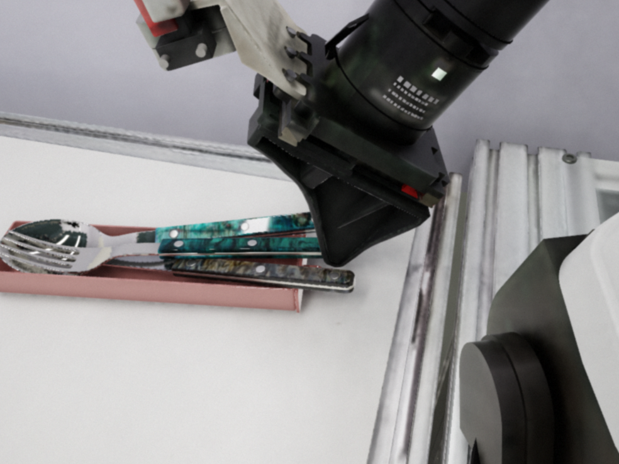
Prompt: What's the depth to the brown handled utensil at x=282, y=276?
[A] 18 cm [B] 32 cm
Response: [B]

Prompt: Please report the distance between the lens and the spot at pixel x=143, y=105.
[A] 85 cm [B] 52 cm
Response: [B]

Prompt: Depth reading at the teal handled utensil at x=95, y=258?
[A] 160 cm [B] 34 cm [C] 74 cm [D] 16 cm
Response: [B]

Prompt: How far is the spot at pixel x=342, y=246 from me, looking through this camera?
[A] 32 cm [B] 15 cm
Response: [A]

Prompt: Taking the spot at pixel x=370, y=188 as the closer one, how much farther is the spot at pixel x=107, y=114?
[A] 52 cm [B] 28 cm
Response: [B]

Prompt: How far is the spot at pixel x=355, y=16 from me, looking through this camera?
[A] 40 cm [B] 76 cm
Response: [A]

